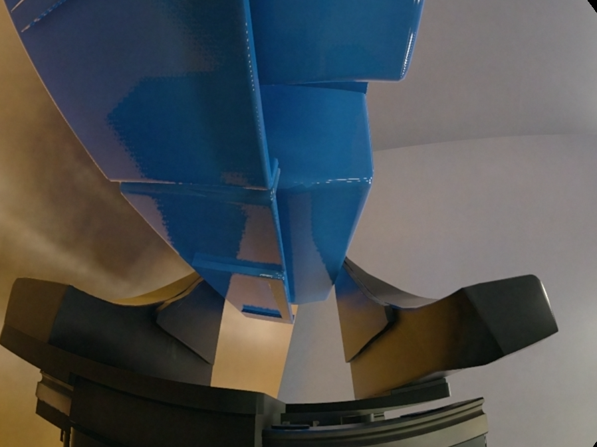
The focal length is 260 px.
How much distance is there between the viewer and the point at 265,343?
29.5 cm

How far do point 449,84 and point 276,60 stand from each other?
456 millimetres

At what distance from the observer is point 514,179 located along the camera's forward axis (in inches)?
13.16

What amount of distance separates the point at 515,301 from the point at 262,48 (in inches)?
2.22

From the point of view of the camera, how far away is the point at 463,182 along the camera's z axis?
387mm

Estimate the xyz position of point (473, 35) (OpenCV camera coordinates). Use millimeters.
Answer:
(266, -284, 252)

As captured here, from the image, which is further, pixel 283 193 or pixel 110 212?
pixel 110 212

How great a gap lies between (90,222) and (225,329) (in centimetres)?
16.7

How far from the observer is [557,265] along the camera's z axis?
0.778 feet

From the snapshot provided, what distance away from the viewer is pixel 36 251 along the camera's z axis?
100mm

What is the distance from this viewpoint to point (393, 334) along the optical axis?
0.065 m

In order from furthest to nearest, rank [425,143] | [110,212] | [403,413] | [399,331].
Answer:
[425,143]
[403,413]
[110,212]
[399,331]

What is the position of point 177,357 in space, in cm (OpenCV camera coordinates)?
(-4.3, 4.7, 7.5)

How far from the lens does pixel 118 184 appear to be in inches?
6.20

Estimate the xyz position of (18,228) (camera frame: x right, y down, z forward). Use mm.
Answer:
(-170, 2, 89)

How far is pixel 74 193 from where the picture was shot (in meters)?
0.126

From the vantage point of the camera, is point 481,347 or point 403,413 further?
point 403,413

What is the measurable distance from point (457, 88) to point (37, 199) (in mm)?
543

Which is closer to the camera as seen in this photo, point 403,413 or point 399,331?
point 399,331

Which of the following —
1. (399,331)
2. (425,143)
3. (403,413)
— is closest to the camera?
(399,331)

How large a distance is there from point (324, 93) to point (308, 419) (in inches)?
4.07

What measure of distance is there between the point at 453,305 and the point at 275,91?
8.2cm

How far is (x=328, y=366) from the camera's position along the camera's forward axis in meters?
0.335
